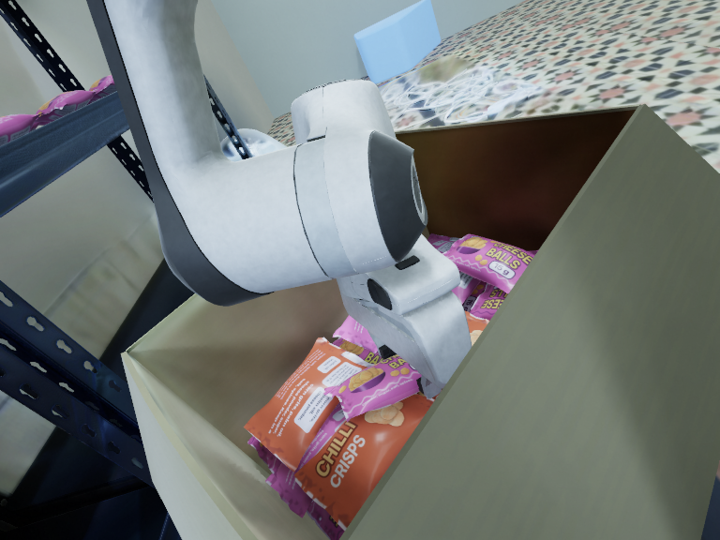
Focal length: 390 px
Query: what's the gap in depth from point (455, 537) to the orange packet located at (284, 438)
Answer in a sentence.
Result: That's about 0.246 m.
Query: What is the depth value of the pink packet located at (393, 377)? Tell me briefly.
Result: 0.408 m.
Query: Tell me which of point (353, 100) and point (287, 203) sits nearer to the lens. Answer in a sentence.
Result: Pretty sure it's point (287, 203).
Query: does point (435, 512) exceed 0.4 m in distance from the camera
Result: no
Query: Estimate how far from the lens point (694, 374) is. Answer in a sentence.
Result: It's about 0.254 m away.
